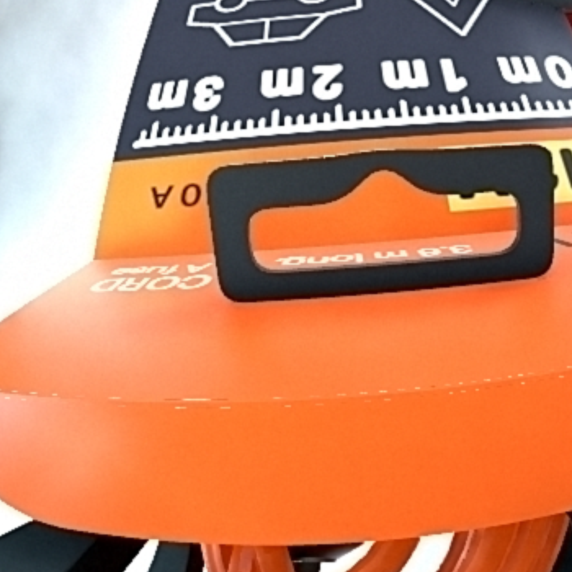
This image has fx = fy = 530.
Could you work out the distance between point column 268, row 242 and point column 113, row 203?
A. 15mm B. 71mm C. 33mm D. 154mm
C. 33mm
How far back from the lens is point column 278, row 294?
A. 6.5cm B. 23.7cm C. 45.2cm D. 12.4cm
A. 6.5cm
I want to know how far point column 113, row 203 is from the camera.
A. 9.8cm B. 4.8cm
A. 9.8cm
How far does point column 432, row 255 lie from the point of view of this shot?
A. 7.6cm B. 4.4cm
A. 7.6cm
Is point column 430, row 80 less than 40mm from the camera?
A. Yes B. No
B. No
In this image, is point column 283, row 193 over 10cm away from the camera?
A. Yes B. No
B. No
